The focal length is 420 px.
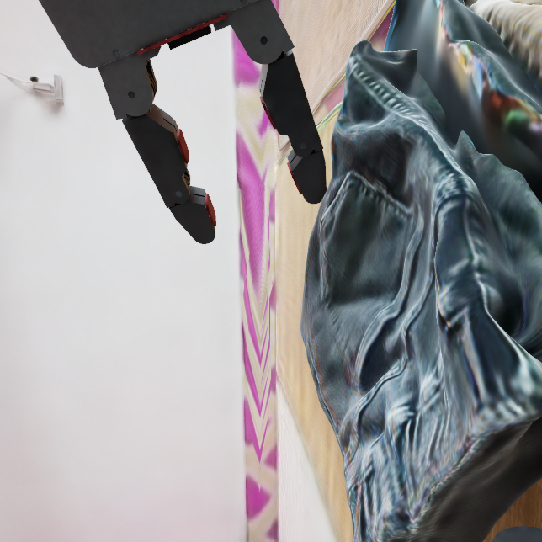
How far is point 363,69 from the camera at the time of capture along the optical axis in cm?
33.0

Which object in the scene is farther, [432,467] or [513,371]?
[432,467]

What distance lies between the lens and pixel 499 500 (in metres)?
0.187

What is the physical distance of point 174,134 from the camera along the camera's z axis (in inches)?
16.13

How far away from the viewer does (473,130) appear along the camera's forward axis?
0.798 ft

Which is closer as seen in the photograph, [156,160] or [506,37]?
[506,37]

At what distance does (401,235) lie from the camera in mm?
278

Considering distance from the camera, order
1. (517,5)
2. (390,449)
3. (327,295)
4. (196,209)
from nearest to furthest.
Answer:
(390,449) < (517,5) < (327,295) < (196,209)

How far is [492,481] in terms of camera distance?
174 millimetres

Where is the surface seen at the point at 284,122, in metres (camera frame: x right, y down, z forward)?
(0.015, -0.136, 0.408)

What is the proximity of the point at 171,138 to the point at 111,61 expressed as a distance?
73mm

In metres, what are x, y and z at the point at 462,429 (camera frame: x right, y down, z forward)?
(0.069, 0.057, 0.142)

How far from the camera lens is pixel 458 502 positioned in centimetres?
18.1

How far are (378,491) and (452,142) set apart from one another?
218 mm

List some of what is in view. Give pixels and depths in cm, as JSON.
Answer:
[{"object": "folded jeans", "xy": [411, 337], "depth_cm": 22.3}, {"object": "dark folded garment", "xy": [515, 109], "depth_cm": 20.1}]

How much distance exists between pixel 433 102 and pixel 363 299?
148 mm

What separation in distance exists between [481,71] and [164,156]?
0.283 m

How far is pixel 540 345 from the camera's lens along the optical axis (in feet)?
0.492
